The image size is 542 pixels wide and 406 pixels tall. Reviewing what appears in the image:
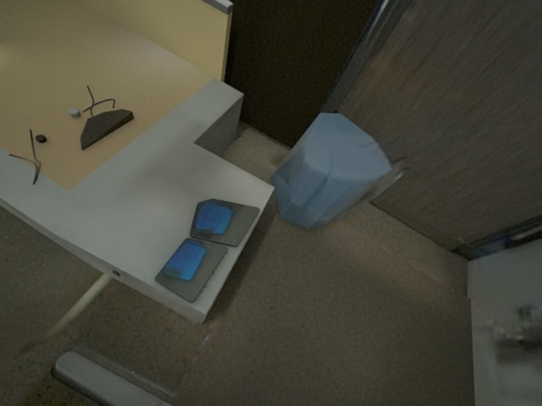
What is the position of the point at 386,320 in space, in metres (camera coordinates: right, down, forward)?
(0.502, 0.513, 1.076)

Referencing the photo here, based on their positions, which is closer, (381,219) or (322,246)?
(322,246)

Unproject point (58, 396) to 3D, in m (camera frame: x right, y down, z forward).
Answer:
(-0.600, 0.548, 0.702)

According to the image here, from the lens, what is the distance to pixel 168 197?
30.07 inches

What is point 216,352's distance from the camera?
0.854 meters

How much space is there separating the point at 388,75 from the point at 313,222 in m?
0.665

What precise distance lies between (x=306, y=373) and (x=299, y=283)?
1.035ft

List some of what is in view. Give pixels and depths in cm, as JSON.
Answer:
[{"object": "blue bin", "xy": [345, 153], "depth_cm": 96.0}]

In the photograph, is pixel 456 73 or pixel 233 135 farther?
pixel 233 135

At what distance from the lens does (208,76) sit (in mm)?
1101

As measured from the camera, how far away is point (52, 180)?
2.282 feet

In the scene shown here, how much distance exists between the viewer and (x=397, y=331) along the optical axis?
1065 mm

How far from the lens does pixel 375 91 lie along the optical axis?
3.407 feet

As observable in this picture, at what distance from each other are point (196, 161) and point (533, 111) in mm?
1191

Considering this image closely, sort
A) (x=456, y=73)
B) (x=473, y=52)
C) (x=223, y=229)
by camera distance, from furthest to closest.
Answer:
(x=456, y=73) > (x=473, y=52) > (x=223, y=229)

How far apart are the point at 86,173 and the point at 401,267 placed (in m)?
1.362

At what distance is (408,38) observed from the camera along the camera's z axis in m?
0.867

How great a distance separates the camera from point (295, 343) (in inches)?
36.77
